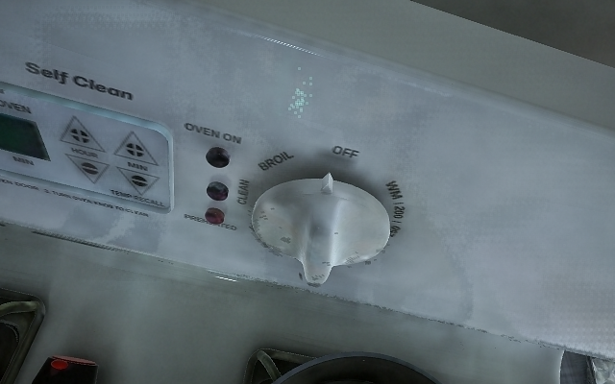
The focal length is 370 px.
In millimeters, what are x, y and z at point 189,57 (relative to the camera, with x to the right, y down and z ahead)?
(-35, -40, 111)

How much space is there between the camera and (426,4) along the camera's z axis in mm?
317

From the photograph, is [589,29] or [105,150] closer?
[105,150]

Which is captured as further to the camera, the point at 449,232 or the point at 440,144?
the point at 449,232

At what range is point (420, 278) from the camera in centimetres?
19.0

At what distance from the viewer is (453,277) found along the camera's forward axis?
0.185 metres

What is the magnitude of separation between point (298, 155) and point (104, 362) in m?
0.269

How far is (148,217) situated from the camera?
177 millimetres

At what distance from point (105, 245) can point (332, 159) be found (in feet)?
0.476

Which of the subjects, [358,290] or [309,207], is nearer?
[309,207]

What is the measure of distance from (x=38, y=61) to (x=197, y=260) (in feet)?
0.387

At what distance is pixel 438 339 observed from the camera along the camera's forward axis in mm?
358

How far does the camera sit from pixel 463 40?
132mm

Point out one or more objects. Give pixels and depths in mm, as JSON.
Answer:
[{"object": "oven knob", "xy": [289, 221], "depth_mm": 139}, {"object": "grate", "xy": [33, 302], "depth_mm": 294}]

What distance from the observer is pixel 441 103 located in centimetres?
11.2

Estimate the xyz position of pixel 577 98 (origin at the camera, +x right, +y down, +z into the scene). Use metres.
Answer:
(0.089, -0.031, 0.124)

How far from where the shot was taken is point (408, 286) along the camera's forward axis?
197 millimetres
